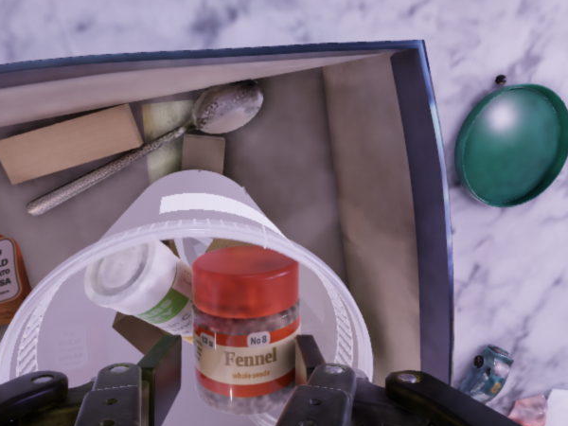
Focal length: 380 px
What's the camera depth reading for pixel x=523, y=307? Use mm.
348 millimetres.
What's the camera depth reading for the small toy car at x=499, y=366? Use mm.
341 millimetres.
What's the camera depth reading for the wooden block at x=112, y=123? Use mm.
211 millimetres.
